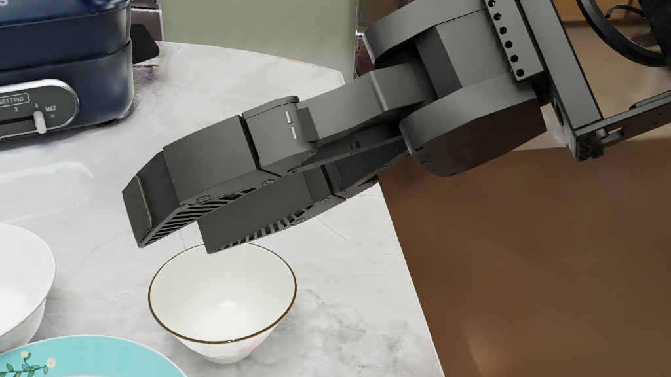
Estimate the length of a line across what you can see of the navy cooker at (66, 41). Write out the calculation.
True span ~ 4.8 cm
Edge pixels: (62, 18), (71, 60)
Span in the image = sqrt((71 - 62)**2 + (60 - 18)**2) = 43 px
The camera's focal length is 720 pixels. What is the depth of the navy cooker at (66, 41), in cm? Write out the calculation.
Depth = focal length * true span / span in the image = 720 * 4.8 / 43 = 80.4 cm
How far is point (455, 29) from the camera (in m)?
0.28
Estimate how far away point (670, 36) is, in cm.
27.7
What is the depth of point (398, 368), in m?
0.58
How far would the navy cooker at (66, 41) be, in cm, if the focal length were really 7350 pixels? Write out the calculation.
Depth = focal length * true span / span in the image = 7350 * 4.8 / 43 = 820.5 cm
